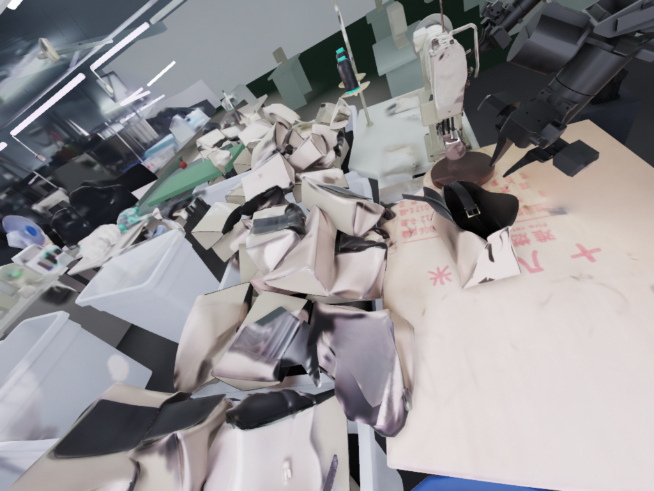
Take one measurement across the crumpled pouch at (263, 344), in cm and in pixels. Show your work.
Real size ≈ 25.3 cm
Edge pixels: (261, 290), (266, 387)
Apparent size = sqrt((266 - 261)^2 + (387 - 290)^2) = 97 px
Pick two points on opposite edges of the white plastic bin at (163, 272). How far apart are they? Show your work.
Real size ≈ 72.0 cm
Edge pixels: (127, 321), (187, 240)
Apparent size = sqrt((187 - 127)^2 + (321 - 240)^2) = 101 px
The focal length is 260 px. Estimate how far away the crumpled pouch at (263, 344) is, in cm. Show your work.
Depth = focal length * real size / apparent size = 260 * 25.3 / 97 = 67.8 cm
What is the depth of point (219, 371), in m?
0.62
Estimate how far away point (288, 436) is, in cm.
51.5
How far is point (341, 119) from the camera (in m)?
1.32
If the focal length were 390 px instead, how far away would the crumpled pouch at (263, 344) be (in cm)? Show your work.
Depth = focal length * real size / apparent size = 390 * 25.3 / 97 = 101.7 cm
